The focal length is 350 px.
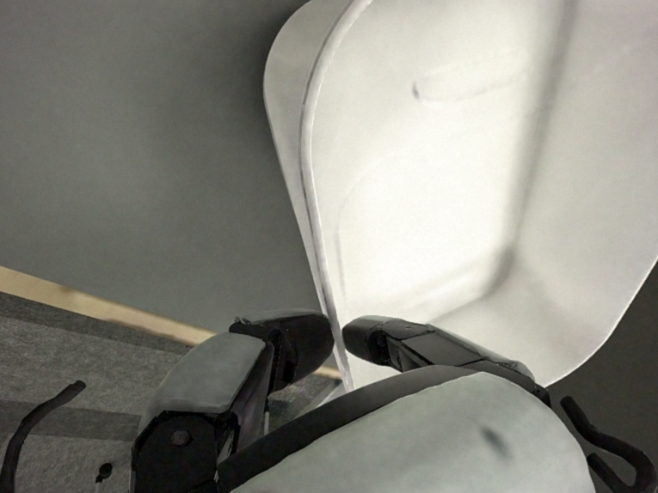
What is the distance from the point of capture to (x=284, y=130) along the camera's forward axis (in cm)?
11.5

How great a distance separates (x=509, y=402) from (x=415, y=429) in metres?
0.022

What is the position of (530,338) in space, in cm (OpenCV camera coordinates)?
(17.3, 7.9, 30.4)

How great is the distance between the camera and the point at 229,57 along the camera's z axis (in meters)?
0.174

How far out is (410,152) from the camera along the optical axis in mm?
218

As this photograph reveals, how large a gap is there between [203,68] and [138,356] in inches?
56.62

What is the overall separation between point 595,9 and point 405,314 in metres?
0.238

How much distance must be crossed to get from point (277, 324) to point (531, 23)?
0.704 ft

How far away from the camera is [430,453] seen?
6.2 cm

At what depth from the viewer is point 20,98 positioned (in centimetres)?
16.1

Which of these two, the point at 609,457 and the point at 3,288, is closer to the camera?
the point at 3,288

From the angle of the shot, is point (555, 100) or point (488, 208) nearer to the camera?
point (555, 100)

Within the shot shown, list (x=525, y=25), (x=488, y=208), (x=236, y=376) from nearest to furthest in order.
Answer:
(x=236, y=376) < (x=525, y=25) < (x=488, y=208)

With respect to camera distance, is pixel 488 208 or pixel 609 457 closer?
pixel 488 208

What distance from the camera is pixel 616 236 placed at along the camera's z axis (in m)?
0.230

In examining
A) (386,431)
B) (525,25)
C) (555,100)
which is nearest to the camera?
(386,431)

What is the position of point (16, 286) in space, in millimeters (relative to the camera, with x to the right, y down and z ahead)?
(-191, 24, 216)

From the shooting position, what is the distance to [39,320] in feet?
3.720

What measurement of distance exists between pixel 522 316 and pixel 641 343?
376 millimetres

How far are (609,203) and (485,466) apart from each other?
233mm

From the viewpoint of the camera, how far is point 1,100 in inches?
6.28

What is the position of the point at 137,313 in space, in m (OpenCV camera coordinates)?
(-0.137, 0.048, 0.253)

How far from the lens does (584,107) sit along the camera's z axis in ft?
0.706
